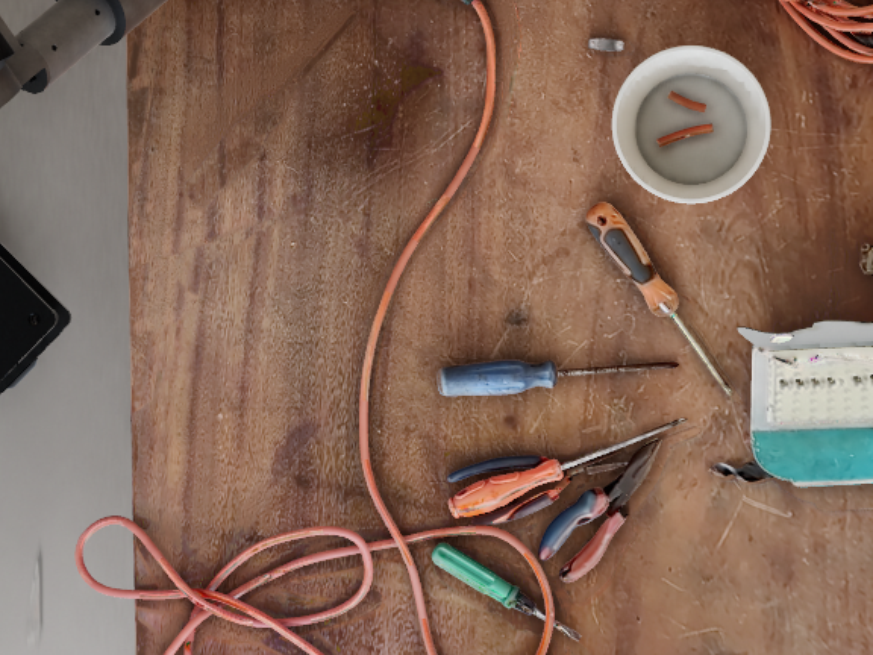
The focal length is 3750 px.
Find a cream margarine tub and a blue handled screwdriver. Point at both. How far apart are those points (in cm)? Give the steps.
Cream margarine tub: pixel (734, 91), depth ≈ 332.8 cm
Blue handled screwdriver: pixel (463, 376), depth ≈ 331.9 cm
Difference in the image plane ≈ 34.9 cm
Depth difference = 332.8 − 331.9 = 0.9 cm
Straight-line distance = √(difference in the image plane² + depth difference²) = √(34.9² + 0.9²) = 34.9 cm
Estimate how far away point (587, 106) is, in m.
3.35
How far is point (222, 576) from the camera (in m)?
3.35
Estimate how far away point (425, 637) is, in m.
3.34
